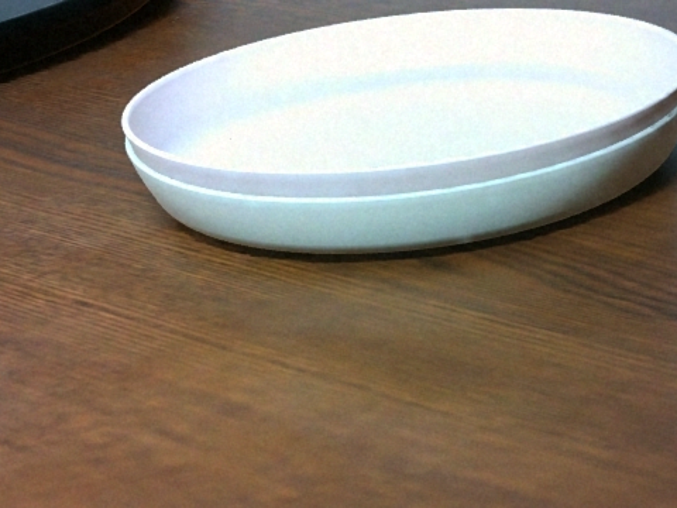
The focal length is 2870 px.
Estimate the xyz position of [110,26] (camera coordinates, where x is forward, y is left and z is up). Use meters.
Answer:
(1.144, 0.091, 0.091)

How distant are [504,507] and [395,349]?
0.367 ft

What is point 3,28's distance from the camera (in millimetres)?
1077

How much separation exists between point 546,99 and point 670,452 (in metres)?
0.27

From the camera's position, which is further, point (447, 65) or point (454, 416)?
point (447, 65)

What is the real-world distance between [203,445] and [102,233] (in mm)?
183

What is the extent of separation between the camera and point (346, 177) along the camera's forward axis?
0.83 metres

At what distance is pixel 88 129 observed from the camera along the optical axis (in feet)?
3.35

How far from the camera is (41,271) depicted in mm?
884

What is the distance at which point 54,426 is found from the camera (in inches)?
30.15

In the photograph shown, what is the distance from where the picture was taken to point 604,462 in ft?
2.30

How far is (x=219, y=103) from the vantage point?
0.97 metres

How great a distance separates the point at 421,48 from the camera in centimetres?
100.1

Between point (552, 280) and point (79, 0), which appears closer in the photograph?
point (552, 280)

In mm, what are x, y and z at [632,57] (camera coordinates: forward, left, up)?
(956, -98, 66)

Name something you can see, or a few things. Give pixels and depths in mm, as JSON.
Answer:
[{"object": "pinkish white plate", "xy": [576, 78], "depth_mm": 972}]

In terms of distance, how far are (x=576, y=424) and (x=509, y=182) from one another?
0.13 m

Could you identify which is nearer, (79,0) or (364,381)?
(364,381)
